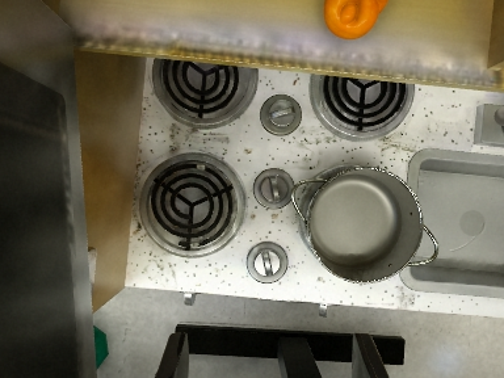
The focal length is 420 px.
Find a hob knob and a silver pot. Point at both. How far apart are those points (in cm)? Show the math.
Hob knob: at (277, 188), depth ≈ 51.6 cm
Silver pot: at (357, 229), depth ≈ 52.1 cm
Offset across the image ≈ 11.3 cm
Depth offset = 52.1 - 51.6 = 0.5 cm
Total distance = √(offset across the image² + depth offset²) = √(11.3² + 0.5²) = 11.3 cm
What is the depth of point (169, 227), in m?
0.516
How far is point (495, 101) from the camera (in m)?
0.546
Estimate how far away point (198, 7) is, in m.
0.291
